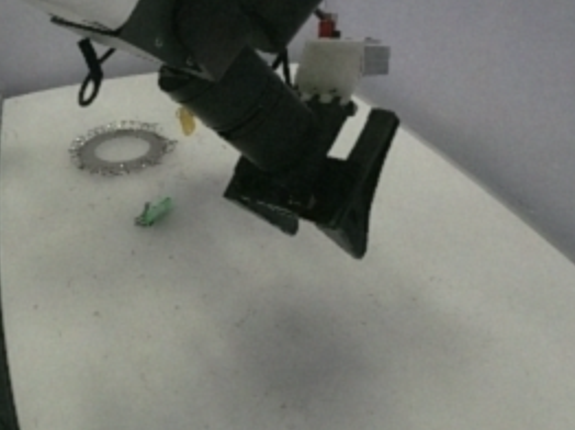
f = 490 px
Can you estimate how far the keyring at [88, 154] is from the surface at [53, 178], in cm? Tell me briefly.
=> Just about 7.2 cm.
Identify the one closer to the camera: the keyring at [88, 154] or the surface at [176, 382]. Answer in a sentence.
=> That would be the surface at [176, 382].
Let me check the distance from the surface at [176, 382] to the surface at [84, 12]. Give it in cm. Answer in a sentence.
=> The distance is about 30.7 cm.
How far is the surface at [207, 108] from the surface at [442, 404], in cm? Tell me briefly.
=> Around 31.5 cm, point to point.
